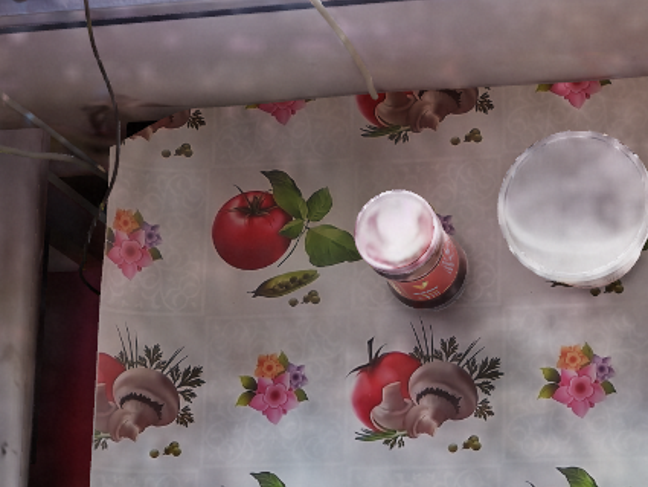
From the viewpoint of this photo, the spot at pixel (253,232) is 5.6 feet away.
The spot at pixel (310,99) has a depth from the camera of 5.6 feet.
The distance between the camera and the spot at pixel (647,80) comes out to 5.4 feet.
Along the camera's viewing axis, the spot at pixel (513,307) is 5.3 feet out.
The distance from the spot at pixel (369,440) to the spot at pixel (253,232) is 0.7 feet.
The spot at pixel (561,303) sits 5.3 feet from the camera.
In camera coordinates, the spot at pixel (369,440) has a depth of 5.3 feet.
Looking through the camera, the spot at pixel (567,321) is about 5.3 feet away.
